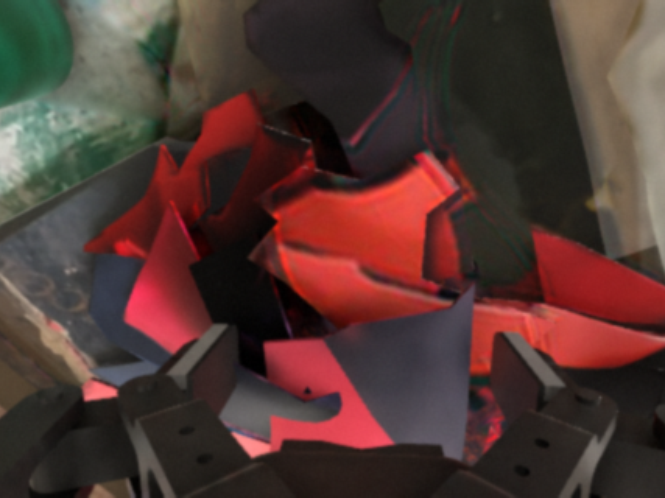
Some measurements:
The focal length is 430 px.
What's the depth to the spot at pixel (109, 364) in inches? Number only.
9.3
I'm wondering how far the spot at pixel (109, 364) is from the spot at pixel (3, 56). In inches, please. Number only.
6.3
Tell me how far into the scene the spot at pixel (306, 168) sits, measured from the camera. In inches, please. Number only.
5.1
What distance separates the spot at pixel (360, 288) from the camera in inches? Number only.
5.8
Range to the spot at pixel (651, 157) in inches? Number only.
6.1
If I'm looking through this camera, how far away is the spot at pixel (411, 178) in inches? Number only.
5.6
Any idea how far the spot at pixel (411, 178) is from the spot at pixel (306, 168) in inches? Number only.
1.4
Let me know the depth of the spot at pixel (461, 330). In inches, please. Number only.
5.4
